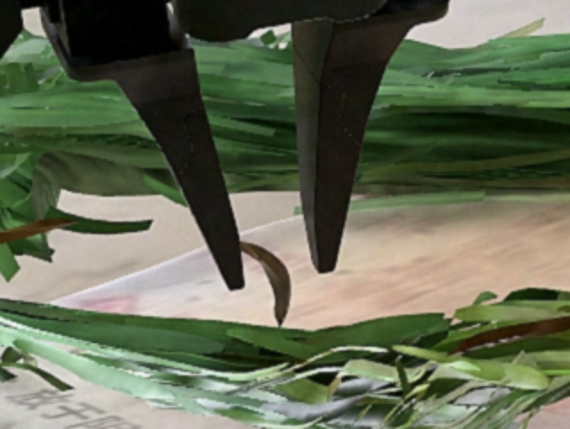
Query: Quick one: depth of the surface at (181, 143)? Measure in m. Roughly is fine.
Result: approx. 1.14 m
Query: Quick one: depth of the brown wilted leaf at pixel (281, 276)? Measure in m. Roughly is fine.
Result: approx. 1.18 m
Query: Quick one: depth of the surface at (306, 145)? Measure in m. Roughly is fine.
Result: approx. 1.17 m
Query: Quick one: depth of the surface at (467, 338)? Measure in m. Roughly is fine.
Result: approx. 1.11 m
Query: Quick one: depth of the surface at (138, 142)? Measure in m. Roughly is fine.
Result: approx. 1.34 m
